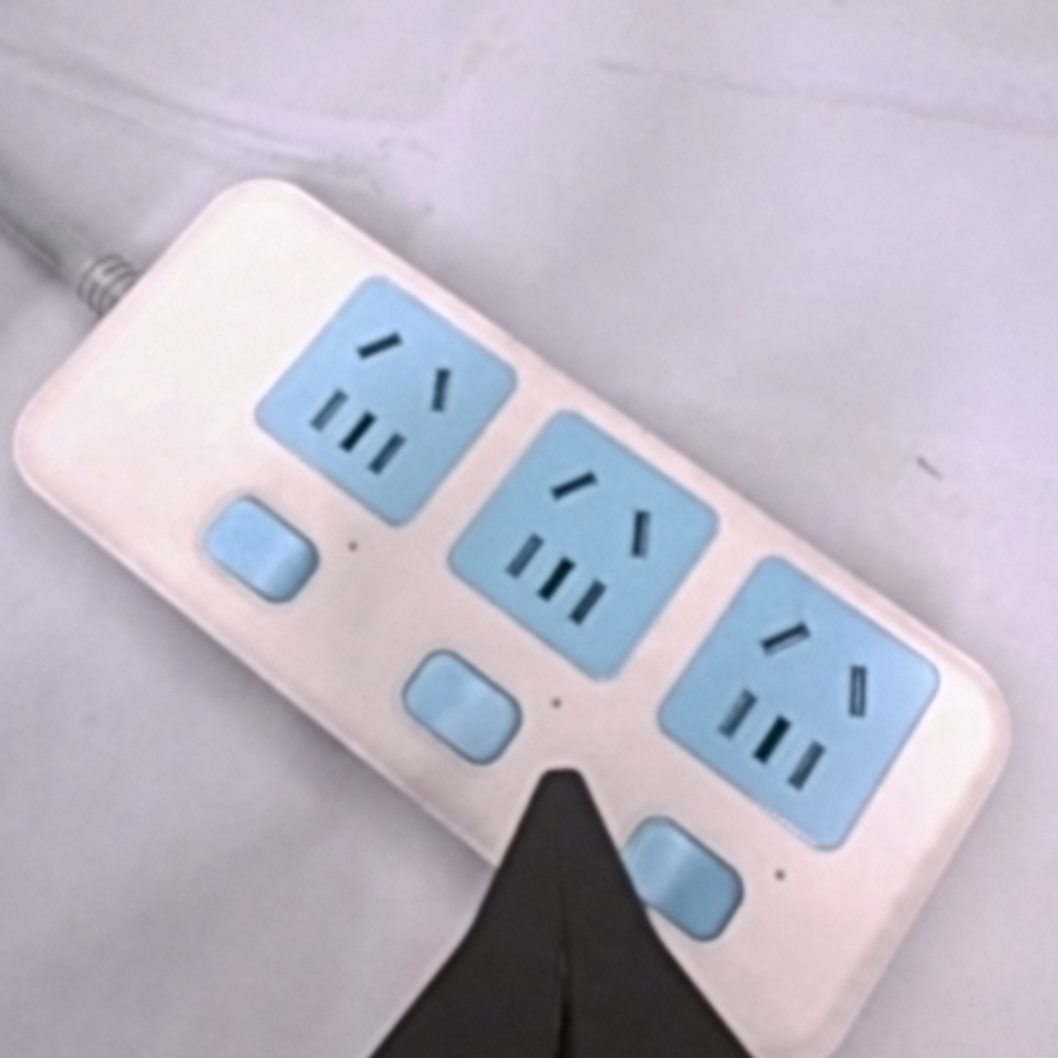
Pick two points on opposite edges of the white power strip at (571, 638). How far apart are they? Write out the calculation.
Physical span: about 18.2 cm
Endpoints: (82, 268), (923, 905)
Span in the image = sqrt((923 - 82)^2 + (905 - 268)^2) = 1055 px
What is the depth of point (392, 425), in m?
0.145
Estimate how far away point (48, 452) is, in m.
0.145
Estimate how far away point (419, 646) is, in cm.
13.7
